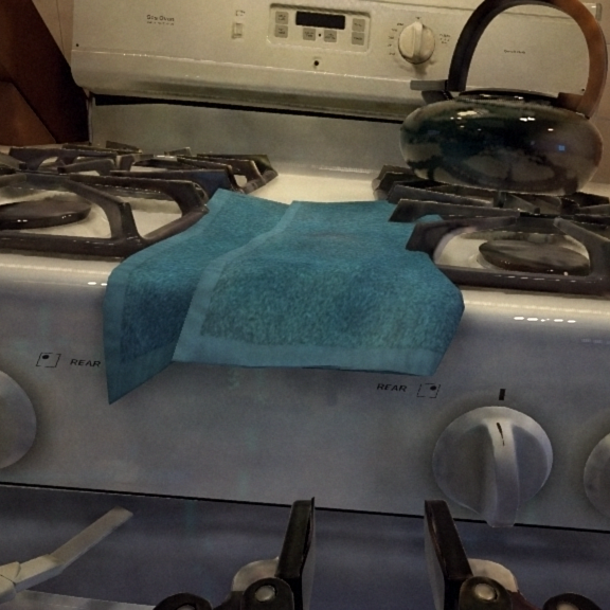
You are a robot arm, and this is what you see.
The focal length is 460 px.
**Question:** As viewed from the wrist camera, by how much is the stove knob seen at (501, 450) above or below the gripper's line (m)? Answer in a sentence.
**Answer:** Nudge it 0.003 meters up.

**Question:** What's nearer the fingertips, the spot at (211, 254) or the blue towel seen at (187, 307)? Answer in a sentence.
**Answer:** Go with the blue towel.

**Question:** Looking at the gripper, is the dark green kettle seen at (558, 138) off to its left or its right? Answer in a sentence.
**Answer:** Pretty sure it's right.

**Question:** how much do we translate the arm in the plane normal to the approach direction to target the burner grate seen at (0, 177)
Answer in m. Answer in a sentence.
**Answer:** The offset is 0.252 meters left and 0.136 meters up.

**Question:** alignment move for the spot at (390, 265) (m)? Answer in a sentence.
**Answer:** Slide 0.013 meters right and 0.082 meters up.

**Question:** Report the depth value at the dark green kettle seen at (558, 138). Answer in m. Answer in a sentence.
**Answer:** The dark green kettle seen at (558, 138) sits about 0.432 meters away.

